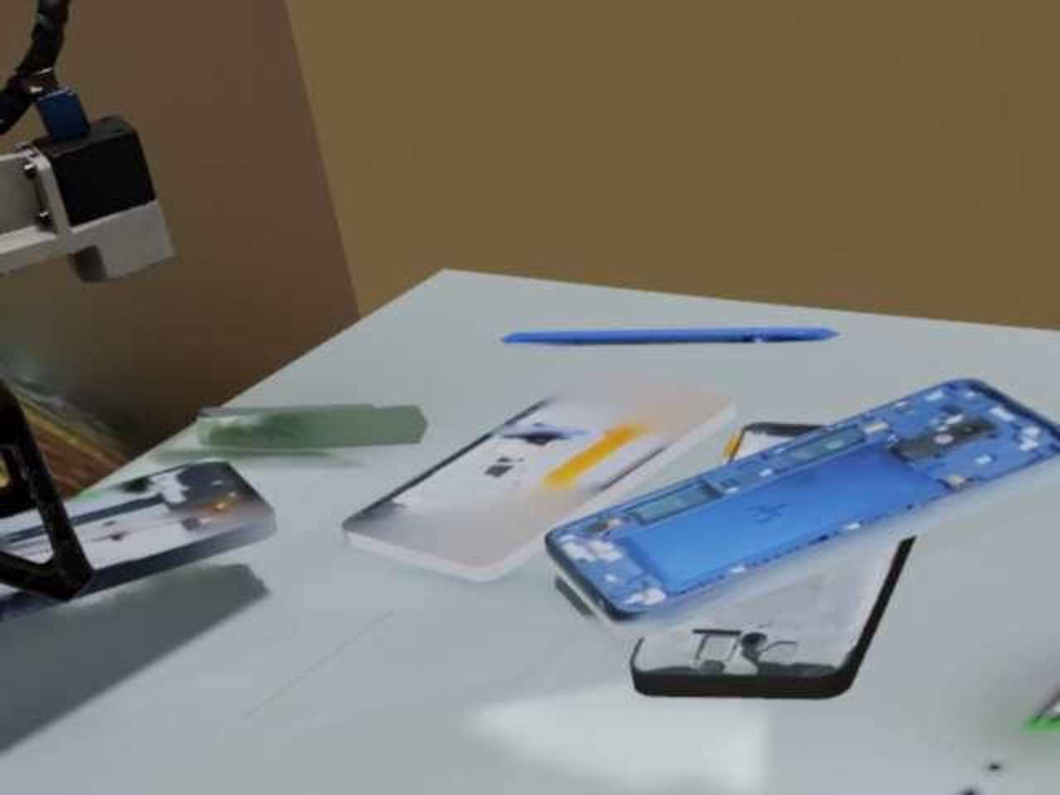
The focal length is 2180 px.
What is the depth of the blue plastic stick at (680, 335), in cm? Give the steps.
Real size: about 15.1 cm
Opposite edges: (502, 339), (841, 333)
Apparent size = sqrt((841 - 502)^2 + (339 - 333)^2) = 339 px
Depth = focal length * real size / apparent size = 2180 * 15.1 / 339 = 97.1 cm
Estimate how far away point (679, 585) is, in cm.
68.6
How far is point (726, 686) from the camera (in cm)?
65.0
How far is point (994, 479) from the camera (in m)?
0.711
